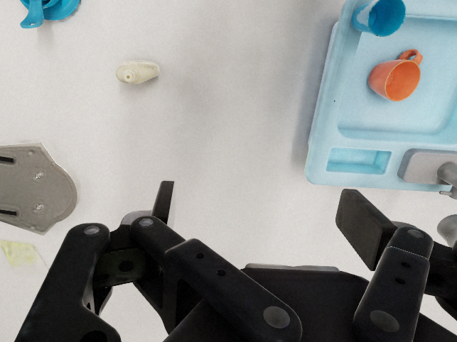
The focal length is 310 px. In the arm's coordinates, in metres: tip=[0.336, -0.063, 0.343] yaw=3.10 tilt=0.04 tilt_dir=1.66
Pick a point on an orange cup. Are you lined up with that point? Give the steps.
Orange cup: pixel (399, 76)
Where the gripper would land: (216, 82)
Gap right in the image ≈ 0.273 m
Gap up in the image ≈ 0.027 m
Image right, in the arm's axes = (cos(yaw), sin(yaw)) = (cos(3.10), sin(3.10)) = (-0.999, 0.042)
Image up, in the arm's axes = (-sin(yaw), cos(yaw)) = (-0.042, -0.999)
Move = gap right × image right + gap up × image up = 0.273 × (-0.999, 0.042) + 0.027 × (-0.042, -0.999) = (-0.274, -0.016) m
New position = tip + move = (0.336, -0.063) + (-0.274, -0.016) = (0.062, -0.079) m
Length of the move = √((-0.274)² + (-0.016)²) = 0.274 m
Lined up (within 0.02 m)? 0.274 ≥ 0.02, so no
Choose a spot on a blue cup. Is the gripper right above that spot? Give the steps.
Blue cup: pixel (374, 18)
Where the gripper would land: (216, 82)
Gap right in the image ≈ 0.185 m
Gap up in the image ≈ 0.103 m
Image right, in the arm's axes = (cos(yaw), sin(yaw)) = (cos(3.10), sin(3.10)) = (-0.999, 0.042)
Image up, in the arm's axes = (-sin(yaw), cos(yaw)) = (-0.042, -0.999)
Move = gap right × image right + gap up × image up = 0.185 × (-0.999, 0.042) + 0.103 × (-0.042, -0.999) = (-0.189, -0.095) m
New position = tip + move = (0.336, -0.063) + (-0.189, -0.095) = (0.147, -0.158) m
Length of the move = √((-0.189)² + (-0.095)²) = 0.212 m
Lined up (within 0.02 m)? 0.212 ≥ 0.02, so no
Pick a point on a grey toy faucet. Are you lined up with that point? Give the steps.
Grey toy faucet: pixel (426, 160)
Where the gripper would land: (216, 82)
Gap right in the image ≈ 0.304 m
Gap up in the image ≈ -0.079 m
Image right, in the arm's axes = (cos(yaw), sin(yaw)) = (cos(3.10), sin(3.10)) = (-0.999, 0.042)
Image up, in the arm's axes = (-sin(yaw), cos(yaw)) = (-0.042, -0.999)
Move = gap right × image right + gap up × image up = 0.304 × (-0.999, 0.042) + (-0.079) × (-0.042, -0.999) = (-0.300, 0.092) m
New position = tip + move = (0.336, -0.063) + (-0.300, 0.092) = (0.036, 0.029) m
Length of the move = √((-0.300)² + 0.092²) = 0.314 m
Lined up (within 0.02 m)? 0.314 ≥ 0.02, so no
